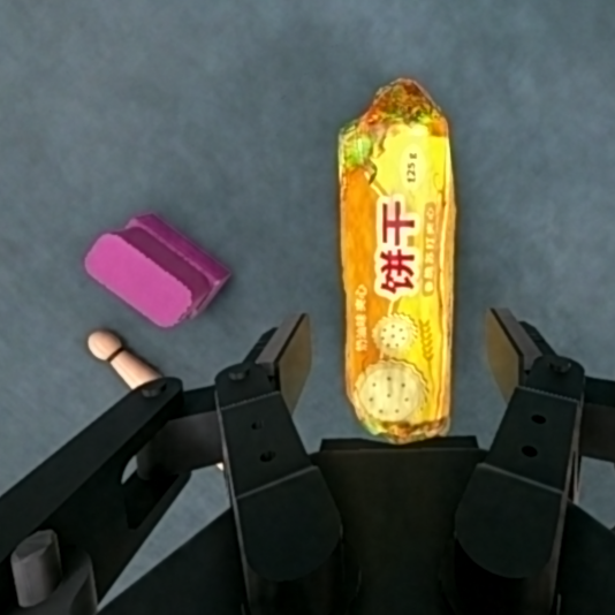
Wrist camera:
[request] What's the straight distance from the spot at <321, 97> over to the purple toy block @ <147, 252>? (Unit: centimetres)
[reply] ~13.0cm
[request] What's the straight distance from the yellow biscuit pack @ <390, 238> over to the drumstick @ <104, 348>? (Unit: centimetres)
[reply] ~20.0cm
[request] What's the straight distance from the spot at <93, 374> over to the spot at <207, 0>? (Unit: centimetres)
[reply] ~25.1cm
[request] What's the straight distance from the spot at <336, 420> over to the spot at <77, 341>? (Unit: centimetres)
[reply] ~17.8cm
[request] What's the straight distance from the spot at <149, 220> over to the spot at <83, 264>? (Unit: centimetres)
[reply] ~6.0cm
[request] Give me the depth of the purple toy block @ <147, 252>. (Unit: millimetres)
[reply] ~240mm
